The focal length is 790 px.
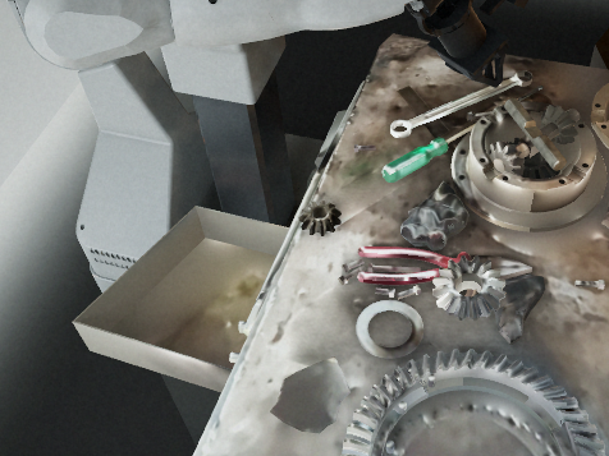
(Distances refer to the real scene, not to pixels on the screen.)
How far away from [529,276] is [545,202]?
107 mm

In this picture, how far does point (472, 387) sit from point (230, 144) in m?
0.723

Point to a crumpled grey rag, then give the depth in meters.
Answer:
[431,231], 1.058 meters

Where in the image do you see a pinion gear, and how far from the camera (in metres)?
[311, 222], 1.092 metres

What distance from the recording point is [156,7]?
911mm

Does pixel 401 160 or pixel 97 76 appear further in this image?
pixel 97 76

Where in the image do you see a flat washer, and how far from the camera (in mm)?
(361, 319), 1005 mm

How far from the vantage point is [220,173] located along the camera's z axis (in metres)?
1.550

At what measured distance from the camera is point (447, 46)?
1.048 m

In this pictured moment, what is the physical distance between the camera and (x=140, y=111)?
1510mm

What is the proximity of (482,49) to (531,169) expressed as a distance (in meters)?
0.178

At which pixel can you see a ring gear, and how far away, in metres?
(537,396), 0.896 metres

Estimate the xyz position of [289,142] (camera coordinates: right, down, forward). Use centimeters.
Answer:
(-3.5, -20.1, 185.5)

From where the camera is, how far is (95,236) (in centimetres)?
157.9

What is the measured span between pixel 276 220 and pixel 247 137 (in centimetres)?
25.6

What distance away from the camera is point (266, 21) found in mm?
933

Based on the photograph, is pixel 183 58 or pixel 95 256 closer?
pixel 183 58

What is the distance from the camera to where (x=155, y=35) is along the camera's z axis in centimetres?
92.8

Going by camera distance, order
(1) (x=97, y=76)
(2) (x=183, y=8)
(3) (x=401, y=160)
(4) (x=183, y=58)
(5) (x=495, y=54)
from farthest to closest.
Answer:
(1) (x=97, y=76), (4) (x=183, y=58), (3) (x=401, y=160), (5) (x=495, y=54), (2) (x=183, y=8)

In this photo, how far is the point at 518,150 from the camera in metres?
1.055

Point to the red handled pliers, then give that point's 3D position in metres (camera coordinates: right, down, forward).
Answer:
(429, 257), at (0.165, 0.039, 1.042)

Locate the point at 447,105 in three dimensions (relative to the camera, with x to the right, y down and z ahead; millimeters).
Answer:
(220, -190, 1219)
